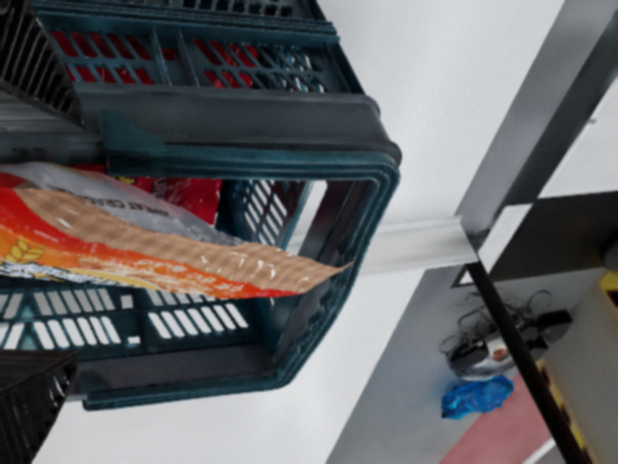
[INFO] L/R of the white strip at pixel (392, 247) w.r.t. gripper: right
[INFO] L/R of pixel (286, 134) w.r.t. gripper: right
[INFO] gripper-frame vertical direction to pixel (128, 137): up
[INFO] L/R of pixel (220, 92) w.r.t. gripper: right
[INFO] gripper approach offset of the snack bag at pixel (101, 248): 0.033 meters
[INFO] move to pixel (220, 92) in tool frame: 0.032 meters right / 0.061 meters up / 0.081 meters forward
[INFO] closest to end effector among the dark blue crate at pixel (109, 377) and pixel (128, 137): pixel (128, 137)
